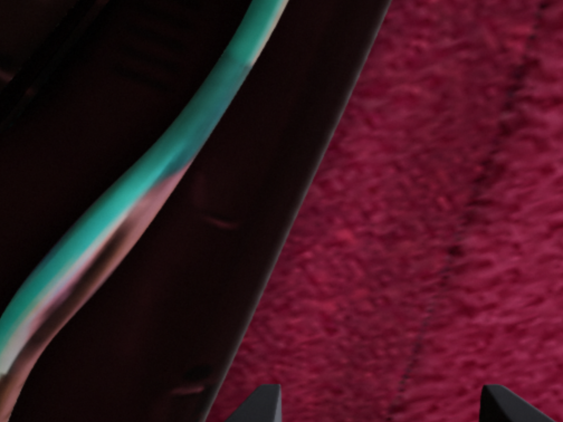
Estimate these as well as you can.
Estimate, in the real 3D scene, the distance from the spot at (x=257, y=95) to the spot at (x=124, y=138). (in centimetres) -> ~2.5 centimetres.
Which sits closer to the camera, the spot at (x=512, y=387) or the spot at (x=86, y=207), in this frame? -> The spot at (x=86, y=207).
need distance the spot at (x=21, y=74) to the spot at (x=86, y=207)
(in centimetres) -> ~2.7 centimetres.
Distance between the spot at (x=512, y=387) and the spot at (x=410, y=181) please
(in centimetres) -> ~5.9 centimetres.
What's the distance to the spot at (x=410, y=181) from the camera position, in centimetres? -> ~21.1 centimetres.
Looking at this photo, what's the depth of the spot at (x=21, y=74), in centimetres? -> ~17.5 centimetres.
